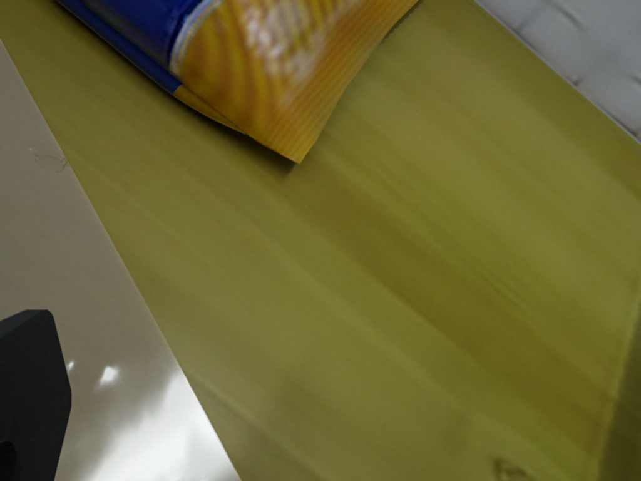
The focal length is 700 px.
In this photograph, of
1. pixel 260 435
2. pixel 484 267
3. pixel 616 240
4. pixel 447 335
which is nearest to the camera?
pixel 260 435

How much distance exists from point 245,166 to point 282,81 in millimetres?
41

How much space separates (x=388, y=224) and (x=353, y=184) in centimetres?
2.3

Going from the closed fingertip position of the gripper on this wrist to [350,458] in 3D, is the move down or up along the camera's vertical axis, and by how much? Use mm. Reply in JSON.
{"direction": "down", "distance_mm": 66}

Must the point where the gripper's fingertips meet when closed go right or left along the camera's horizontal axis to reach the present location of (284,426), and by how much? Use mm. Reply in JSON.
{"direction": "left", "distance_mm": 20}

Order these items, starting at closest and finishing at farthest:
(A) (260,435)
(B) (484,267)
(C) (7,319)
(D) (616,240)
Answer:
(C) (7,319)
(A) (260,435)
(B) (484,267)
(D) (616,240)

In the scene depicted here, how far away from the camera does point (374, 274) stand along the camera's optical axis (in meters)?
0.289

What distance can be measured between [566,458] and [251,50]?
0.684 ft

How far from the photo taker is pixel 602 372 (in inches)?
12.48

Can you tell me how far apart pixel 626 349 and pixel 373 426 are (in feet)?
0.468

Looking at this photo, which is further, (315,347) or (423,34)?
(423,34)

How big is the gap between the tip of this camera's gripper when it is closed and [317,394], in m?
0.183

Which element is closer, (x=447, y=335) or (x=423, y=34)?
(x=447, y=335)

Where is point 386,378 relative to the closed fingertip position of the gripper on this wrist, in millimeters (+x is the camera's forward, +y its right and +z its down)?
(192, 18, 41)

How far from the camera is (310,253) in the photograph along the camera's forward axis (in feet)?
0.919

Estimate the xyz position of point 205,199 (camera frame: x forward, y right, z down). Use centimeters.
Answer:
(27.1, -4.5, -1.6)

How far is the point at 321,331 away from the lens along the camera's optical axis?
0.268 meters

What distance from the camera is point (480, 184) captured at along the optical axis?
0.333 meters

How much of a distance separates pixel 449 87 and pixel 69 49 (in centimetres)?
18.1

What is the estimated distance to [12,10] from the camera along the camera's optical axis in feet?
0.886

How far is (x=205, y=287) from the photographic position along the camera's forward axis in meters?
0.257

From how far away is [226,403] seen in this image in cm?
24.3

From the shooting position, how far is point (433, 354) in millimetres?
285

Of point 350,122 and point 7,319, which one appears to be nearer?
point 7,319

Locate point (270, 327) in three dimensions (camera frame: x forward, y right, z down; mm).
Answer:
(261, -19, 33)

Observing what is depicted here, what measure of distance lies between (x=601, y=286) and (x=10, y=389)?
1.044ft

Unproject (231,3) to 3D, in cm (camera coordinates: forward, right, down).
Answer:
(25.4, -3.3, -8.7)
